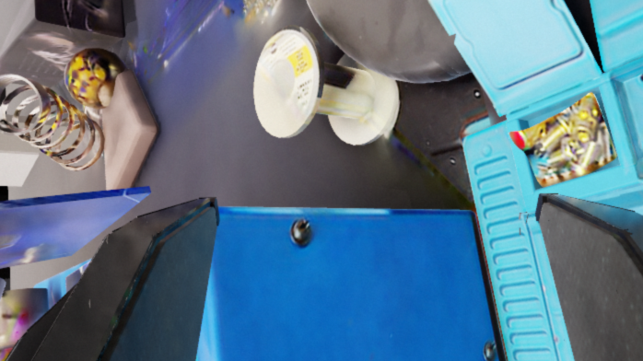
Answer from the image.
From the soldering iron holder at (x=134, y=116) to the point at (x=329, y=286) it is 0.374 metres.
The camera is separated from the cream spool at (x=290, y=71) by 0.270 metres.
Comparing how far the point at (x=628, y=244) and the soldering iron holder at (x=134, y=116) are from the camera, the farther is the soldering iron holder at (x=134, y=116).
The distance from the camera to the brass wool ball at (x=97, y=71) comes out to 0.530 metres.
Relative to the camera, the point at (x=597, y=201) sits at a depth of 0.206 metres.
